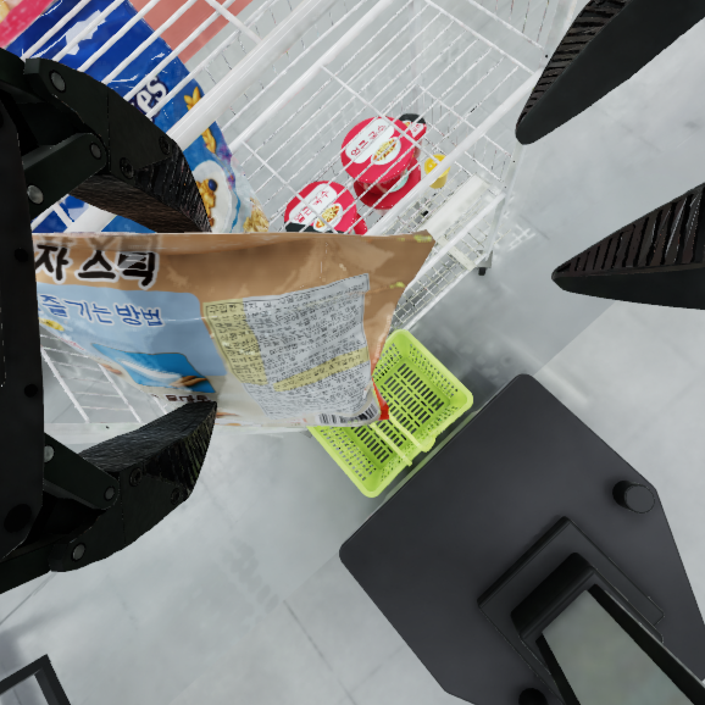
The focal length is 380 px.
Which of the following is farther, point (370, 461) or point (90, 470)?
point (370, 461)

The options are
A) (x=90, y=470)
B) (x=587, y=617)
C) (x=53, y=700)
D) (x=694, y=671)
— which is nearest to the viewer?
(x=90, y=470)

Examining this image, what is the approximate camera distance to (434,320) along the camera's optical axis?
3.610ft

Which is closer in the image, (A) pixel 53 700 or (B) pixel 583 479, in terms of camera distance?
(B) pixel 583 479

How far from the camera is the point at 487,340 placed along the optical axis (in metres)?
1.06

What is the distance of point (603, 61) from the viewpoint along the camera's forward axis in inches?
6.12

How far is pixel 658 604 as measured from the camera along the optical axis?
2.244 feet

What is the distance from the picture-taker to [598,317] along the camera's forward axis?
1012 mm

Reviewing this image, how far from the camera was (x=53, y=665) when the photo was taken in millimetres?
1144

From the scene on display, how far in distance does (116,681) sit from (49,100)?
5.082 feet

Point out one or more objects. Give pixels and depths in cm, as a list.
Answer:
- snack rack (287, 32): 22.9 cm
- green basket (382, 468): 104.4 cm

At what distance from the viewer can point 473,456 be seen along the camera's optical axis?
2.613ft

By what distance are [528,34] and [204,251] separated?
158.4cm

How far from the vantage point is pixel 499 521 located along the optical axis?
0.76 meters

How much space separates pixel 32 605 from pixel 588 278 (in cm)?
171.7

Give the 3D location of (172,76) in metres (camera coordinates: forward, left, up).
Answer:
(0.348, 0.162, 0.249)

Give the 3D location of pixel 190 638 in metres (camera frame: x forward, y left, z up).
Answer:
(1.077, 0.458, -0.814)

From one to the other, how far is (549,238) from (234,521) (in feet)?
4.05
